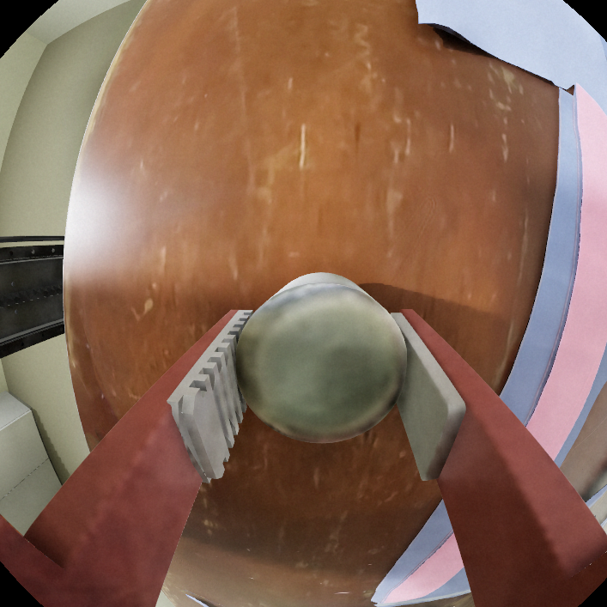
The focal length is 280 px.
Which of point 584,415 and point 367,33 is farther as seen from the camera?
point 584,415

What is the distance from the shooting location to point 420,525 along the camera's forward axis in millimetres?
128

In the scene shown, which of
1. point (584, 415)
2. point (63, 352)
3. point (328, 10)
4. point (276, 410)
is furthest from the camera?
point (63, 352)

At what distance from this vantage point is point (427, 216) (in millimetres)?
99

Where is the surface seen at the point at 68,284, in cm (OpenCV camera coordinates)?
(-13.3, -1.2, 11.6)

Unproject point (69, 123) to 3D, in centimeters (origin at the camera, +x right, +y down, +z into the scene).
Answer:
(-123.4, -95.4, 85.1)

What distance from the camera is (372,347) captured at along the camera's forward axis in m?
0.05

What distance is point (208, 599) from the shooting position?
0.18 meters

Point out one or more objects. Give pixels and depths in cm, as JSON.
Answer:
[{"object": "grey-green thread spool", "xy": [300, 378], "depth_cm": 5.6}, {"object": "pink strip", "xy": [549, 431], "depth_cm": 10.8}, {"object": "blue fabric", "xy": [530, 356], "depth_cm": 10.3}]

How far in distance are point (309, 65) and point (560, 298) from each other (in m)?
0.16

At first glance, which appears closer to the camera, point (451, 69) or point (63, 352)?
point (451, 69)

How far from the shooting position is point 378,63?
0.287ft

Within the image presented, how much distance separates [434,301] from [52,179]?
5.612 ft

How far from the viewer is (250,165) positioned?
10.0 cm

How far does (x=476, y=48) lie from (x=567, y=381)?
19.1cm

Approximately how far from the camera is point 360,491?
124 mm

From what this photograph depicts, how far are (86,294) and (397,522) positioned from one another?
22.7 cm

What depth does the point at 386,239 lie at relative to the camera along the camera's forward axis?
0.334ft
